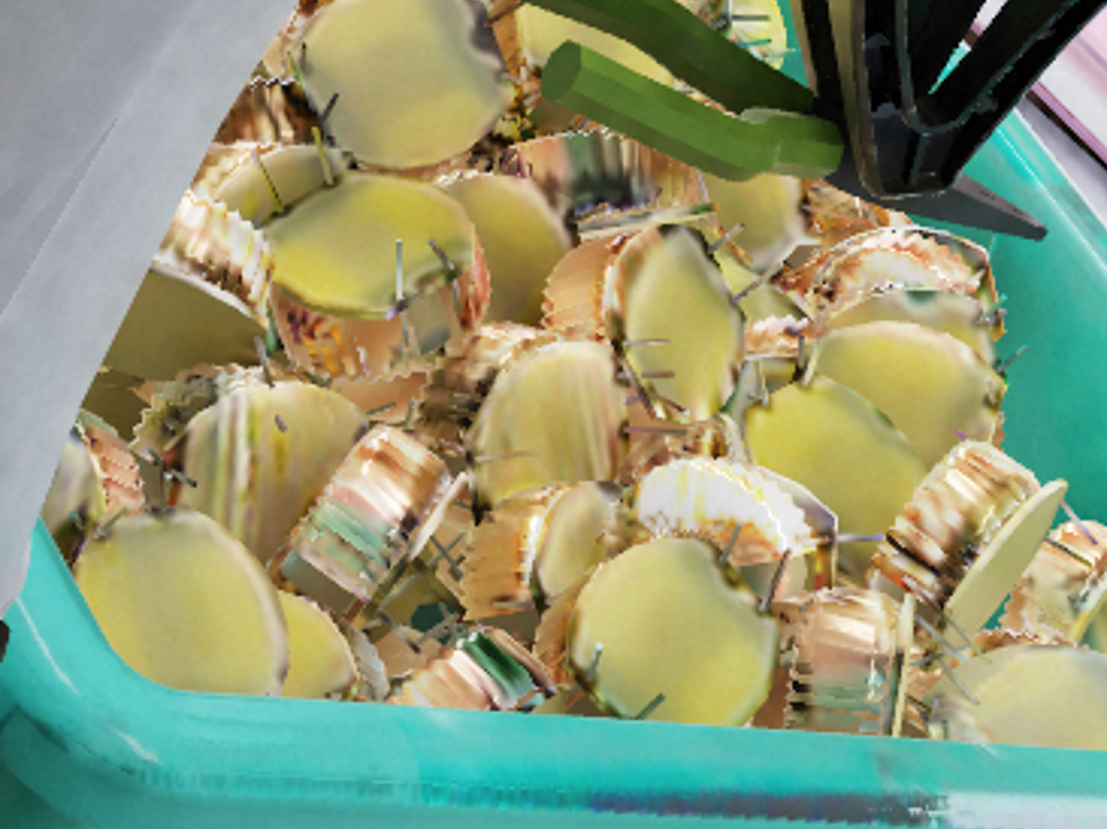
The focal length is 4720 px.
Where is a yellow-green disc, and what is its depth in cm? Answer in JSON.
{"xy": [636, 298], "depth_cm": 67.5}
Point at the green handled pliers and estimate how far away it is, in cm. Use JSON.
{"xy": [645, 16], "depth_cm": 66.6}
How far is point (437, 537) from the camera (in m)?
0.680
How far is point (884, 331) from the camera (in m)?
0.713
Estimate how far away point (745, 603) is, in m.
0.636
